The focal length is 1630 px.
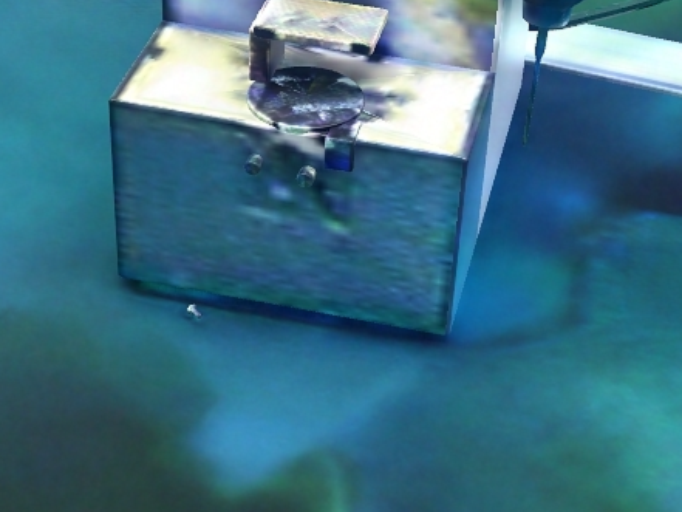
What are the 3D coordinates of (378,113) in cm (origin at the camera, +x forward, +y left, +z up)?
(58.4, -1.3, 5.1)

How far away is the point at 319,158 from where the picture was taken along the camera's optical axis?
1.891 feet

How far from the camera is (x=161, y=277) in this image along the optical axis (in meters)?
0.63

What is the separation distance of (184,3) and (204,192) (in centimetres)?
7.8

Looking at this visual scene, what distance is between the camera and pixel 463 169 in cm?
56.5

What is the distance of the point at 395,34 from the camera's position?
61.0 cm

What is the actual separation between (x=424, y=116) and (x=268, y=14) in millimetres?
67

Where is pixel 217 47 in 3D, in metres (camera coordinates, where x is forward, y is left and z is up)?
(0.616, 0.047, 0.079)

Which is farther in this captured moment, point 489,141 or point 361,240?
point 489,141

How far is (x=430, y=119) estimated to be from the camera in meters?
0.58

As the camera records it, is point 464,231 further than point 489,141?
No

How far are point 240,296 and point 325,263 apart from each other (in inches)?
1.56

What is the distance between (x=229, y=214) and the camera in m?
0.60

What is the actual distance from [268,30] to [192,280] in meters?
0.10

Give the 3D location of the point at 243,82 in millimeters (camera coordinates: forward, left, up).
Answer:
(596, 35, 63)

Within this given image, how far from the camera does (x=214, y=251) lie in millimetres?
612

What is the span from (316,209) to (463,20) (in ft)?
0.29

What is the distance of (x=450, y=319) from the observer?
0.61m

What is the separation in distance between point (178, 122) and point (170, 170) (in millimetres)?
21

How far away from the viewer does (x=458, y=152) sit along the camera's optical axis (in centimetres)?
56.6
